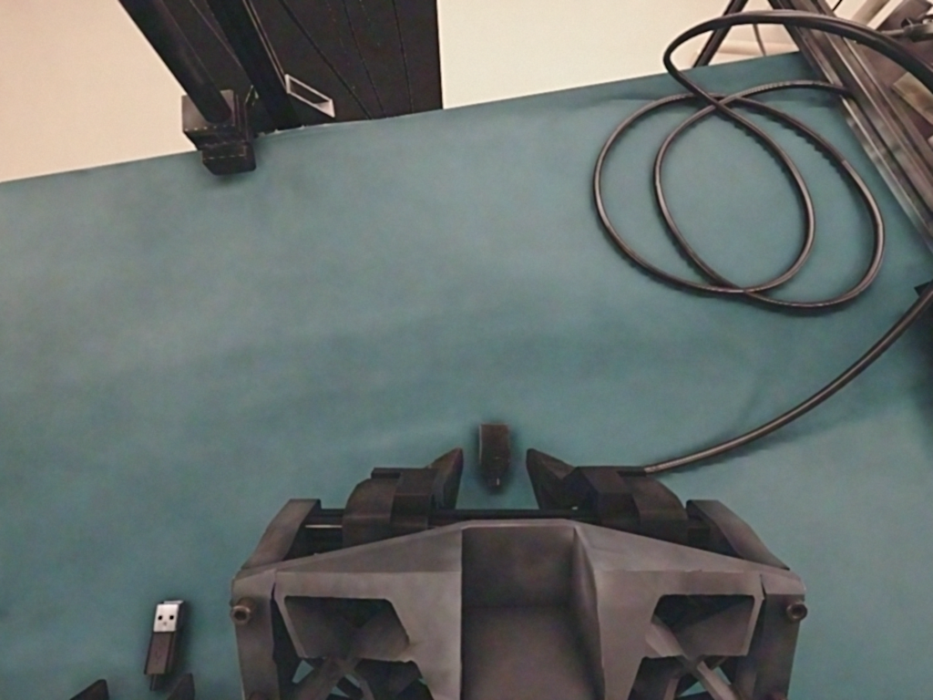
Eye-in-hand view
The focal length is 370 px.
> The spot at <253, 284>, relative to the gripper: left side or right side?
Left
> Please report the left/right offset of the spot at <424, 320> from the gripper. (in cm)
4.2 centimeters left
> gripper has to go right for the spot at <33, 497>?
No
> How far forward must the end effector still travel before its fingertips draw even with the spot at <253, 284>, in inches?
2.5 inches
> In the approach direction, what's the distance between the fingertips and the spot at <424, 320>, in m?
0.054 meters
